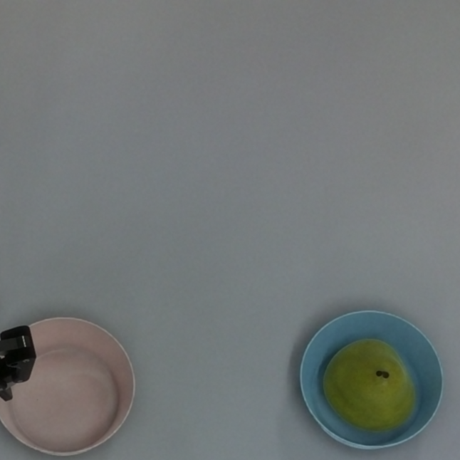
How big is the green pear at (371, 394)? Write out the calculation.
Physical size ≈ 7.8 cm
Endpoints: (347, 345), (389, 429)
Size in pixels = √((389 − 347)² + (429 − 345)²) = 94 px
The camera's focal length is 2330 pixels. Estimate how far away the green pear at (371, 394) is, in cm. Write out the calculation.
Distance = focal length × physical size ÷ size in pixels = 2330 × 7.8 ÷ 94 = 193.3 cm
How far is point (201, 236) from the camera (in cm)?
201.4
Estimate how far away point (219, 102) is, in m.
2.05
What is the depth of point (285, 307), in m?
2.00
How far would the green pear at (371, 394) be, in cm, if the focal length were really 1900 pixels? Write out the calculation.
Distance = focal length × physical size ÷ size in pixels = 1900 × 7.8 ÷ 94 = 157.7 cm
